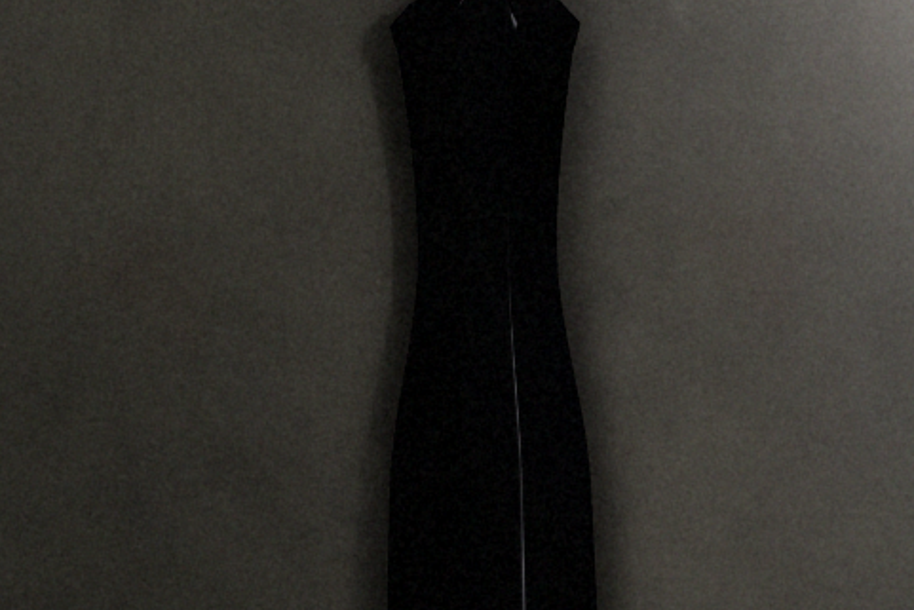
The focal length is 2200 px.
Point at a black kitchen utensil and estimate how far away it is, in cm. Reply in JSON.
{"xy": [474, 88], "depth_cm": 25.2}
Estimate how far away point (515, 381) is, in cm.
25.9
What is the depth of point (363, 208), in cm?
26.6
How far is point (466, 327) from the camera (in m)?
0.258
